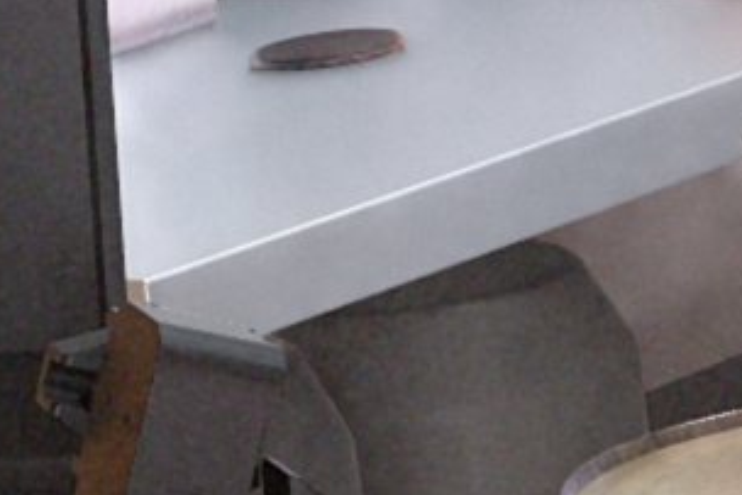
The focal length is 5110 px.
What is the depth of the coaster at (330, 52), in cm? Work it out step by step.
Actual size ≈ 7.6 cm
Edge pixels: (249, 60), (404, 38)
Size in pixels = √((404 − 249)² + (60 − 38)²) = 157 px
Distance = focal length × actual size ÷ size in pixels = 5110 × 7.6 ÷ 157 = 247.4 cm
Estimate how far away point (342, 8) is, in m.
2.61
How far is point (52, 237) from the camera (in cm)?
135.1
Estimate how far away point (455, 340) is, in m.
2.46
